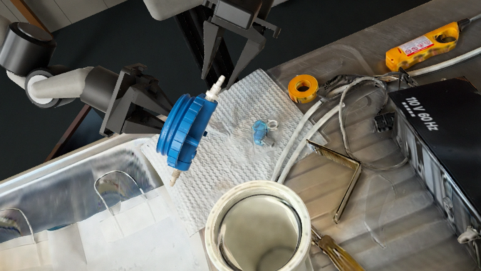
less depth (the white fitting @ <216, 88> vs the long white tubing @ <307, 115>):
white fitting
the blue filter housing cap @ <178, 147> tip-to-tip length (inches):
4.3
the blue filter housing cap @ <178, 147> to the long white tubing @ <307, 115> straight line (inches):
10.2
